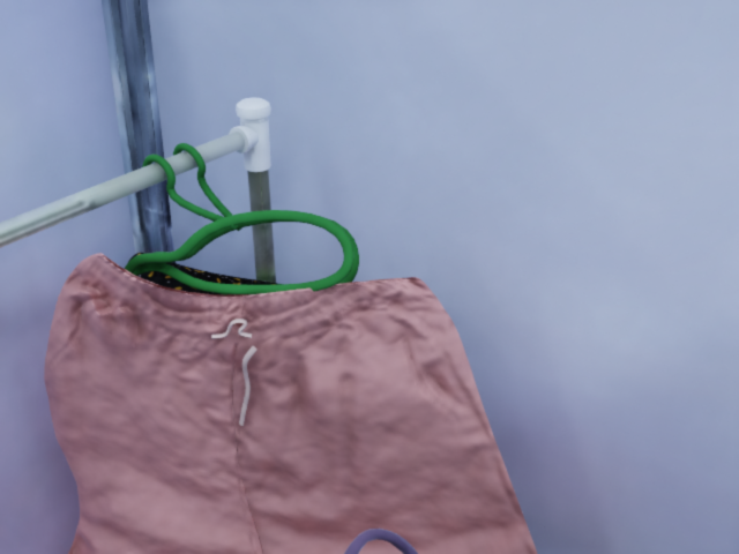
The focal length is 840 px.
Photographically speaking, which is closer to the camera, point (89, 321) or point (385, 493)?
point (89, 321)

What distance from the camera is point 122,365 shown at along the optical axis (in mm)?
731

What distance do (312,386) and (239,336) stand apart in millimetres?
76

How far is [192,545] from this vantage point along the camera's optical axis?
85.8 cm

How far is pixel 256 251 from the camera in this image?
815mm

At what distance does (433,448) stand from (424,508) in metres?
0.10

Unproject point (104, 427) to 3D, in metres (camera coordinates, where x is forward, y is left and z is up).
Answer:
(0.794, 0.251, -0.143)

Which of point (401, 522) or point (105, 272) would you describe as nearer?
point (105, 272)

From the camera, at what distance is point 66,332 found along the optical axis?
715 mm

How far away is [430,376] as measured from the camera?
2.314 feet

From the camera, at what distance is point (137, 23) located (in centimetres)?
86.7

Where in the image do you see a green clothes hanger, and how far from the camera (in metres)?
(225,211), 0.708 metres

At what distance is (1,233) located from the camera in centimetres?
56.8

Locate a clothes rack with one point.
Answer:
(116, 192)

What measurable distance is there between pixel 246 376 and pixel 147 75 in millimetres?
373

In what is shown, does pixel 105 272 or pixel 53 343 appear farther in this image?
pixel 53 343

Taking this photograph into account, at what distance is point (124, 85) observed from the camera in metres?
0.89

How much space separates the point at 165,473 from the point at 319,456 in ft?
0.53

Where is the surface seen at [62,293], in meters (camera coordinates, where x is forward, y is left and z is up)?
(0.696, 0.254, -0.014)
